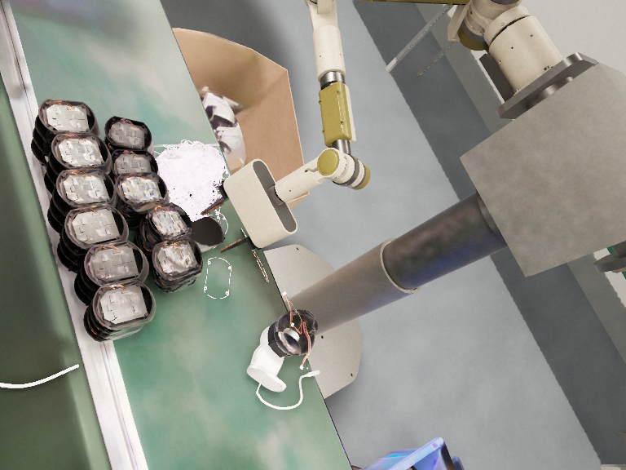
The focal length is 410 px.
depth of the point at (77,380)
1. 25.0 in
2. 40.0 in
1
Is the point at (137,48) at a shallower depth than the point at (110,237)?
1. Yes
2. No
2
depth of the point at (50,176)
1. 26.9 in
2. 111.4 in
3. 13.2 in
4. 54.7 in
1
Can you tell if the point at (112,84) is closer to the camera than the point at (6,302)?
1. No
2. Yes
1
